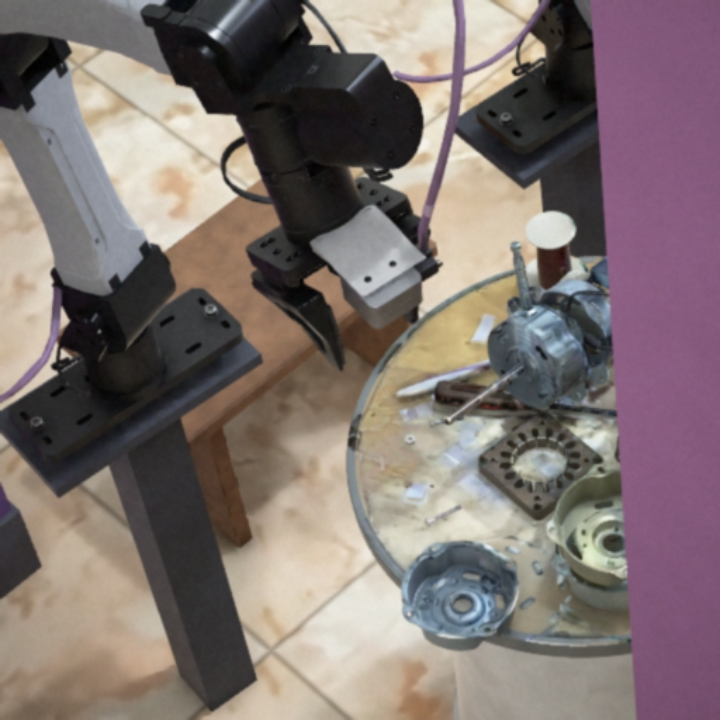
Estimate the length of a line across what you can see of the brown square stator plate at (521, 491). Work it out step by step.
Real size ≈ 7.6 cm
Edge pixels: (504, 494), (571, 431)
Apparent size = √((571 − 504)² + (494 − 431)²) = 92 px
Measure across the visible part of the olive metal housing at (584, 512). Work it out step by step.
Real size ≈ 8.1 cm
Edge pixels: (582, 476), (589, 580)
Apparent size = √((589 − 582)² + (580 − 476)²) = 104 px
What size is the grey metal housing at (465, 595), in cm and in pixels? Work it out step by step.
Real size ≈ 8.9 cm
Edge pixels: (401, 595), (518, 595)
Apparent size = 518 − 401 = 117 px
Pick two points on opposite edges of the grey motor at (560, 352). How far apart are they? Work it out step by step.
Real size ≈ 10.1 cm
Edge pixels: (493, 327), (608, 371)
Apparent size = √((608 − 493)² + (371 − 327)²) = 123 px
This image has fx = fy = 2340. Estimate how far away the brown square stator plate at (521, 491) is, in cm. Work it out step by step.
Distance from the camera = focal length × real size ÷ apparent size = 2340 × 7.6 ÷ 92 = 193.3 cm
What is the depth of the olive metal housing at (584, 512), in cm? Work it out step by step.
Distance from the camera = focal length × real size ÷ apparent size = 2340 × 8.1 ÷ 104 = 182.2 cm
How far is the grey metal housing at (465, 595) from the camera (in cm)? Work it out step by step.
Distance from the camera = focal length × real size ÷ apparent size = 2340 × 8.9 ÷ 117 = 178.0 cm
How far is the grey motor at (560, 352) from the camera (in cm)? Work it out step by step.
Distance from the camera = focal length × real size ÷ apparent size = 2340 × 10.1 ÷ 123 = 192.1 cm
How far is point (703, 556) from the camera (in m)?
0.849
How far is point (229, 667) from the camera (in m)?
2.275
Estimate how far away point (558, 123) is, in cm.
206.1
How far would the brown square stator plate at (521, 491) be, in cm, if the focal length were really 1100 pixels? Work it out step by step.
Distance from the camera = focal length × real size ÷ apparent size = 1100 × 7.6 ÷ 92 = 90.9 cm
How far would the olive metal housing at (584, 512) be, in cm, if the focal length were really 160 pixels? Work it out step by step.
Distance from the camera = focal length × real size ÷ apparent size = 160 × 8.1 ÷ 104 = 12.5 cm
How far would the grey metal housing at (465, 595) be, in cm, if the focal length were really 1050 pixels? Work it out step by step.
Distance from the camera = focal length × real size ÷ apparent size = 1050 × 8.9 ÷ 117 = 79.9 cm
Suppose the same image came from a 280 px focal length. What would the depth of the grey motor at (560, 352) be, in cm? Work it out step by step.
Distance from the camera = focal length × real size ÷ apparent size = 280 × 10.1 ÷ 123 = 23.0 cm
